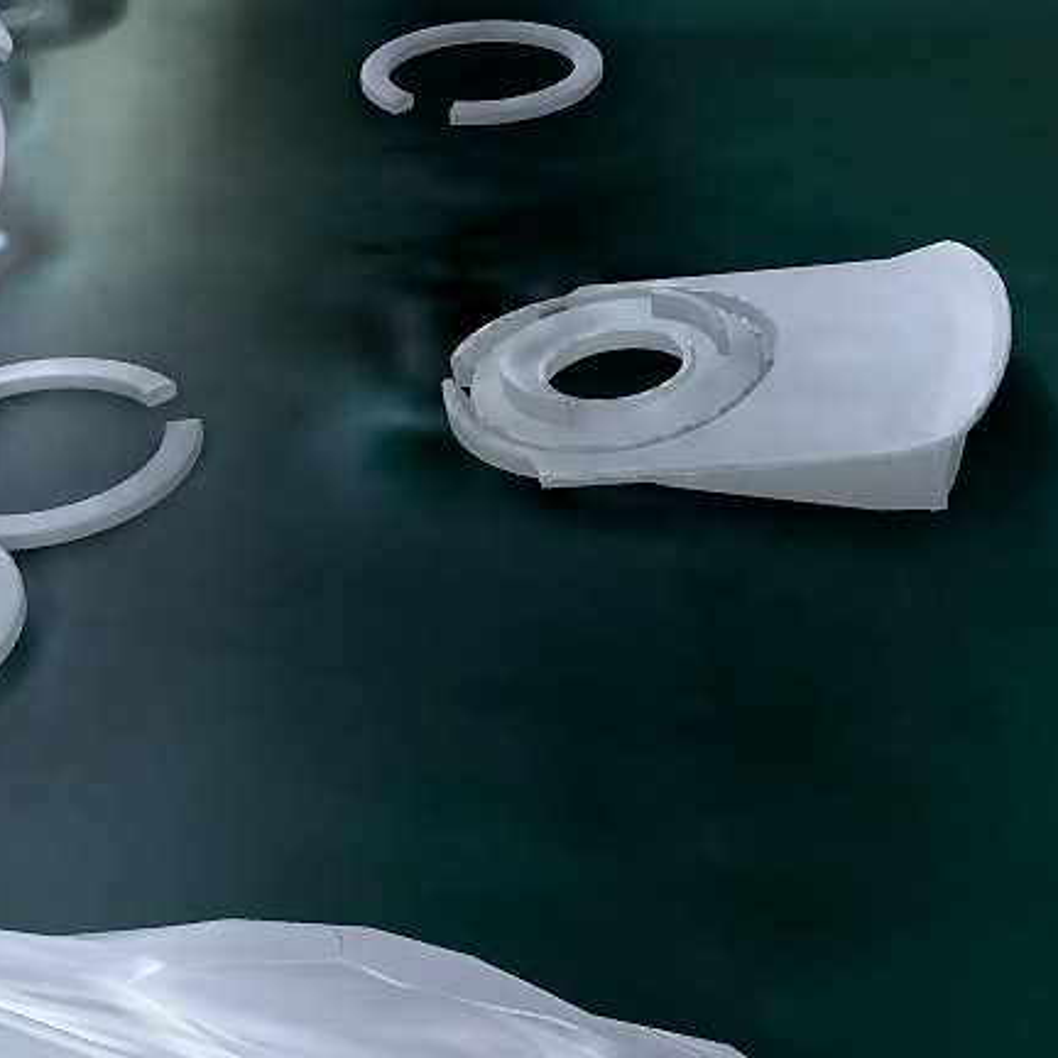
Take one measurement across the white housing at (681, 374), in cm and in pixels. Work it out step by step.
Physical size ~ 8.7 cm
Opposite edges: (453, 374), (1003, 374)
Size in pixels = 1003 - 453 = 550 px
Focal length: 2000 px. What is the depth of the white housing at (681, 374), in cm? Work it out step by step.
Depth = focal length * physical size / size in pixels = 2000 * 8.7 / 550 = 31.6 cm
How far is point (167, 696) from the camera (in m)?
0.262
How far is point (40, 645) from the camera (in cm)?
27.2
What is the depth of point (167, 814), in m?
0.243
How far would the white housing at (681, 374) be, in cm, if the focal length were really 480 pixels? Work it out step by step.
Depth = focal length * physical size / size in pixels = 480 * 8.7 / 550 = 7.6 cm
